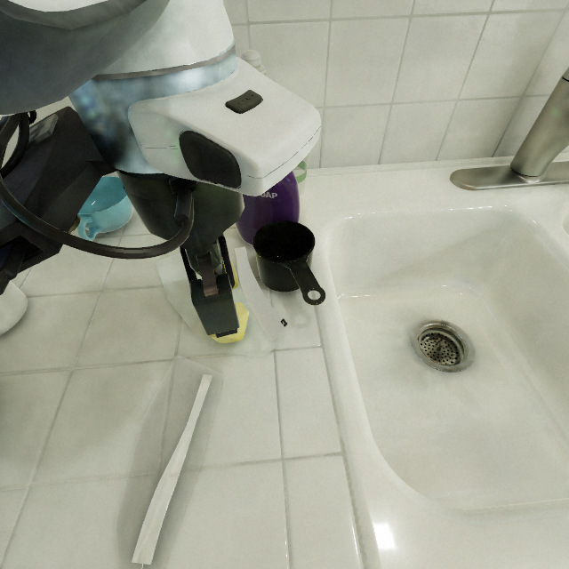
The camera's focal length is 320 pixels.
The clear plastic wrap at [181, 395] appears at a camera distance of 32.9cm.
Between the long white strip at [152, 537] and the clear plastic wrap at [181, 395], the distance is 11.5cm.
Of the long white strip at [152, 537] and the black cup at [295, 253], the lower depth value goes to the long white strip.
The range from the camera to the point at [170, 103] is 14.3cm.
The camera depth at the point at [232, 26] is 42.9cm.
The distance between the lens and the point at [54, 264] is 46.1cm.
